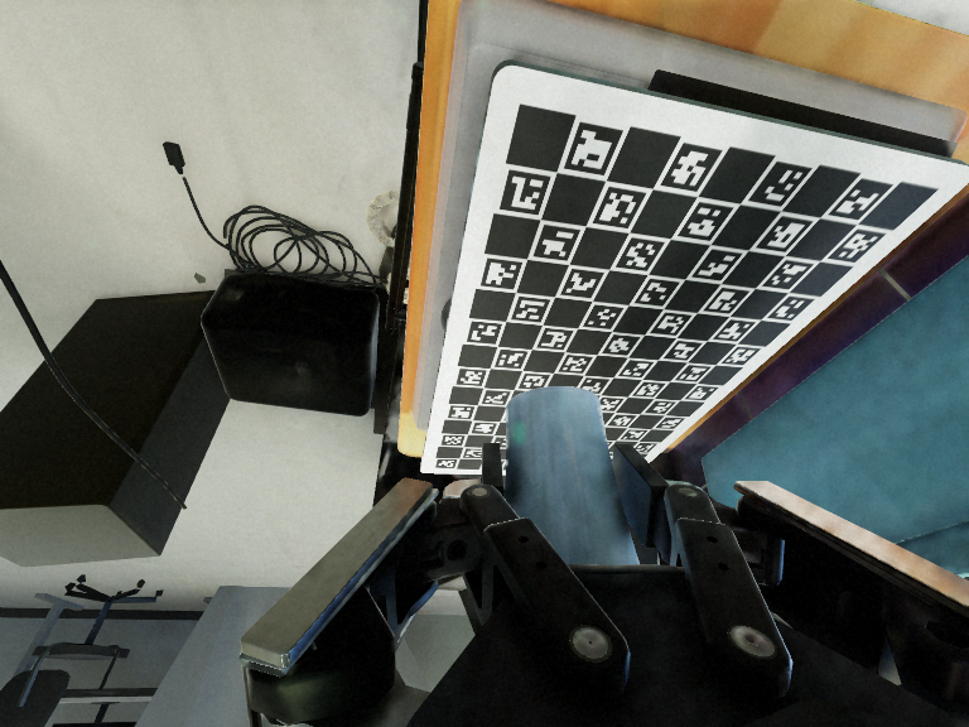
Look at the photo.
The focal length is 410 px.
The gap between the jaw tips and the checkered marker board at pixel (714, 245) is about 0.121 meters.
